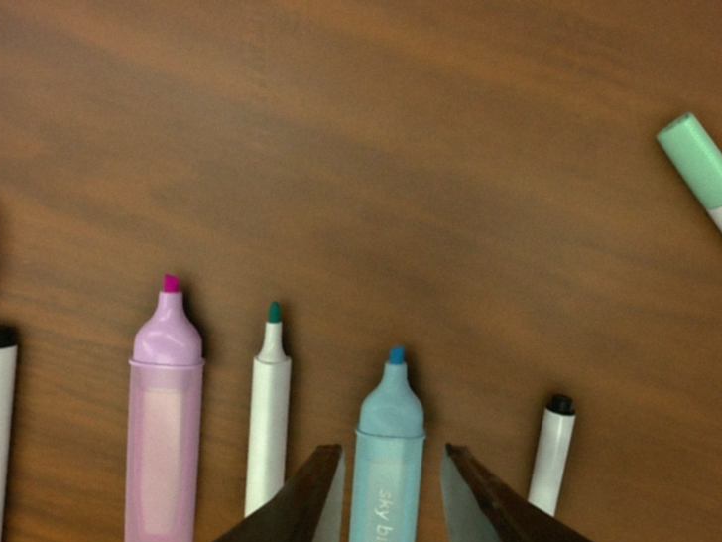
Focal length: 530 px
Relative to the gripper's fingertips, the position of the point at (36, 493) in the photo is lower.
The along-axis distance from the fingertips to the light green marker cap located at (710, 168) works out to 77 millimetres.
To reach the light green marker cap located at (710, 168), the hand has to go right.
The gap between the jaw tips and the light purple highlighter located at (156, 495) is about 103 millimetres.
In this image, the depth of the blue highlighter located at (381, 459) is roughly 179 millimetres.
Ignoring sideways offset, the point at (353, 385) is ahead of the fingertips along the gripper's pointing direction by 50 millimetres.
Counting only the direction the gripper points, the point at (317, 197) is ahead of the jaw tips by 84 millimetres.
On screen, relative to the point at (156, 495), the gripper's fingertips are higher.
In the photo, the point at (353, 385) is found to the left of the gripper.
